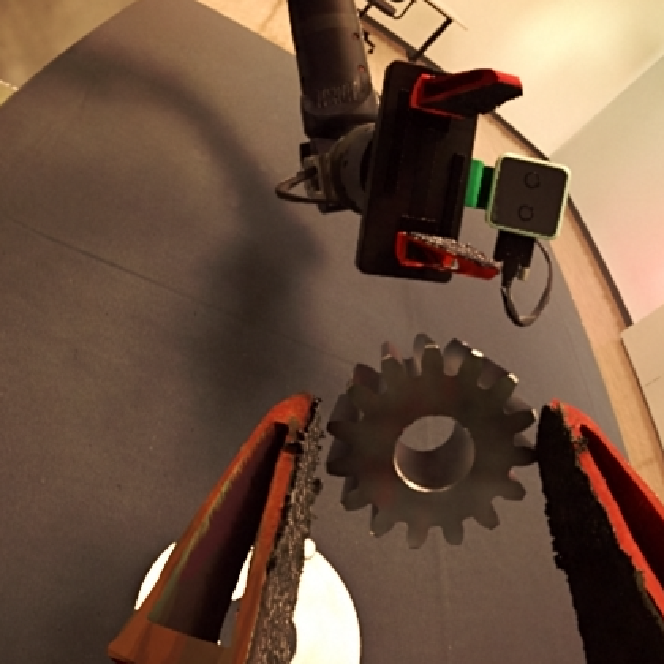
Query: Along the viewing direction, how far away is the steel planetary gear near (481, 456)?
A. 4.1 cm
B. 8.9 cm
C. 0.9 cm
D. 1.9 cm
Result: B.
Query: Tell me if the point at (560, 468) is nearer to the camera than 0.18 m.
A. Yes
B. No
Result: A.
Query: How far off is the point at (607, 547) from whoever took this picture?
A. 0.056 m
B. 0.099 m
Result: A.
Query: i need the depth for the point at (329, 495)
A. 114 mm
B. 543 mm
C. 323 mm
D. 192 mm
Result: C.
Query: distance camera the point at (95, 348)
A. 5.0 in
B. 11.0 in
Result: B.
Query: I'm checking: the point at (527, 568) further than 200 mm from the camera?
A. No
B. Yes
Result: B.
